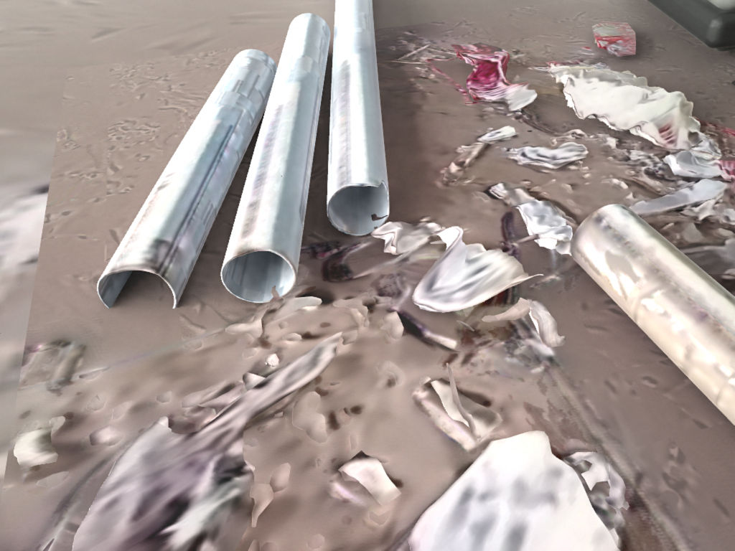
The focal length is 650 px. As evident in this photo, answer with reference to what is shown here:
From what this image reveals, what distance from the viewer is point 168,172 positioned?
946 mm

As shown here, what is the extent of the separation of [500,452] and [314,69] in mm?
819

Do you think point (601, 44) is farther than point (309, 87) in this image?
Yes

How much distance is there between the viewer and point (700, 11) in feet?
4.25

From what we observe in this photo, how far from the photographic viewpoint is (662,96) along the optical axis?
1128 mm

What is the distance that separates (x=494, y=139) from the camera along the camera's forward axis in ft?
3.71

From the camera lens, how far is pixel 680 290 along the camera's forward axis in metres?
0.70

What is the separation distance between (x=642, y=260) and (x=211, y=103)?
0.73 metres

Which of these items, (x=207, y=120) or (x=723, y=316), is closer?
(x=723, y=316)

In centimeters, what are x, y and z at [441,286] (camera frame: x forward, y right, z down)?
(82.5, 9.4, 1.4)

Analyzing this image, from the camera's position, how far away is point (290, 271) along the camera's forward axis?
0.85 meters

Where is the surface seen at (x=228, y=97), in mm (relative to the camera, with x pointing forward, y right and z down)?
(1117, -238, -305)

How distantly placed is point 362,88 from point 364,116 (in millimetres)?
103

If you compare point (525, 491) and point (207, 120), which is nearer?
point (525, 491)

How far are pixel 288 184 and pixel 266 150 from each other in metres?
0.09

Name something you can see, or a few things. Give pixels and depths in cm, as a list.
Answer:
- pale half-round pipe (182, 191): 90.8 cm
- crumpled whitish sheet (593, 89): 116.8 cm
- stained beige pipe (703, 350): 66.5 cm
- small crumpled scrap (400, 237): 91.2 cm
- pointed white scrap (469, 267): 84.1 cm

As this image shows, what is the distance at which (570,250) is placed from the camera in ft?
2.78

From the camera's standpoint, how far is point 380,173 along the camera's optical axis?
3.032ft
